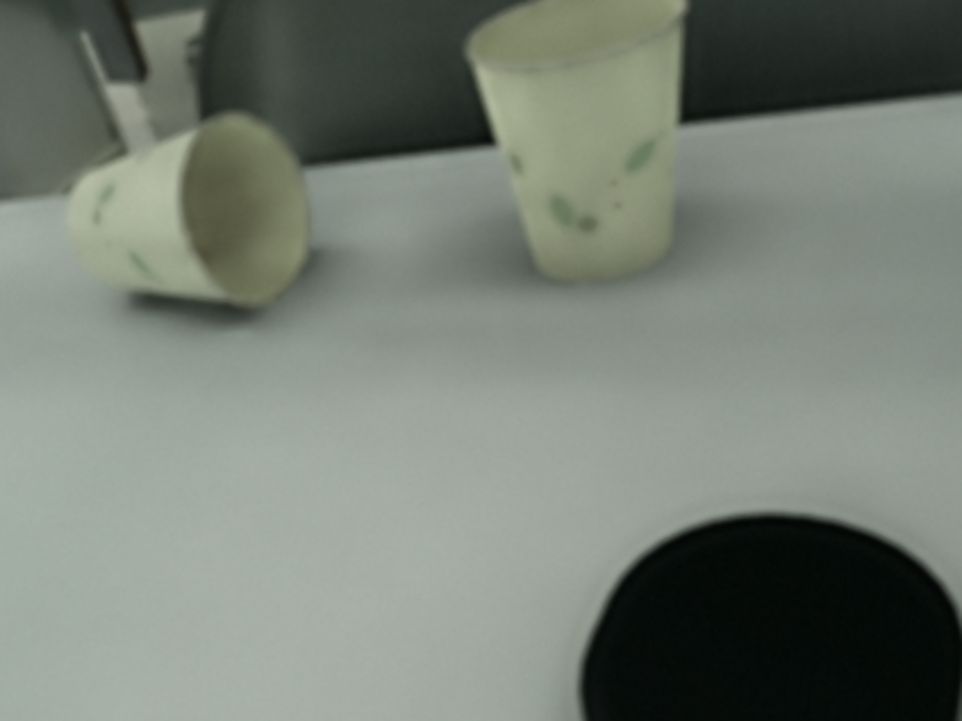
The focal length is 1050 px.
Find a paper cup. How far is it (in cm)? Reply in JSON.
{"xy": [176, 237], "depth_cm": 40.0}
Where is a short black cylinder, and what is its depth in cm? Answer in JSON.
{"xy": [849, 676], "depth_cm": 19.9}
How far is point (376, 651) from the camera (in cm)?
27.2
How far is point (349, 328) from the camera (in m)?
0.405
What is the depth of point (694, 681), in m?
0.207
